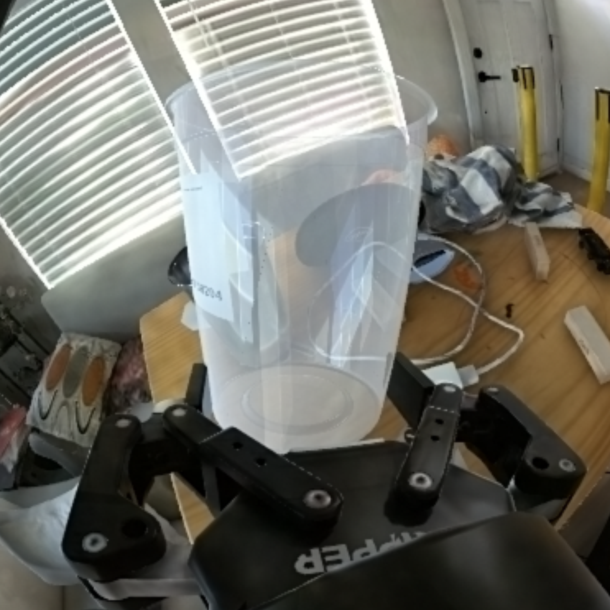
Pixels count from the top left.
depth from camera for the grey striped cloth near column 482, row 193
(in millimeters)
About 350 millimeters.
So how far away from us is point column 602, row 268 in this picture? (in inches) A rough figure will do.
About 11 inches.
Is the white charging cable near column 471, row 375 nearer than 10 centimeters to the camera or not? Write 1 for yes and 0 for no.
0
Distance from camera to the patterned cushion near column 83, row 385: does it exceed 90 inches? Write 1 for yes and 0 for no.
0
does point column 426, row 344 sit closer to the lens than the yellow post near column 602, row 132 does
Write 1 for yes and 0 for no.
1
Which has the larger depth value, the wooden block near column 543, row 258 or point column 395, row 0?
Point column 395, row 0.
